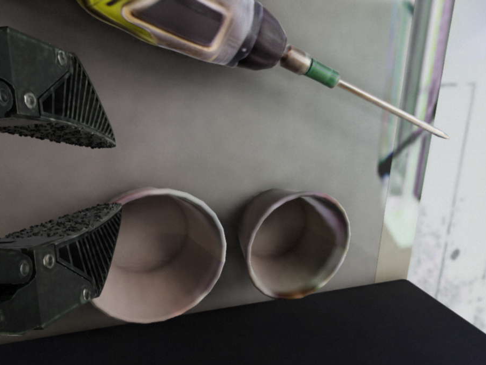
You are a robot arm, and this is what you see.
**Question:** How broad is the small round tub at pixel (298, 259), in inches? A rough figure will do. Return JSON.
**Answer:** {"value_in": 3}

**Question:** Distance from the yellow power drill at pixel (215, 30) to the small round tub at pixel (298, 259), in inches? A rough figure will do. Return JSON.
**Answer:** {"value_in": 7}

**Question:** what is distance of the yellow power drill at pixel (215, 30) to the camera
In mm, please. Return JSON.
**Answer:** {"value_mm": 230}

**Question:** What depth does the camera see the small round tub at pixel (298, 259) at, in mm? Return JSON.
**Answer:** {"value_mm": 346}

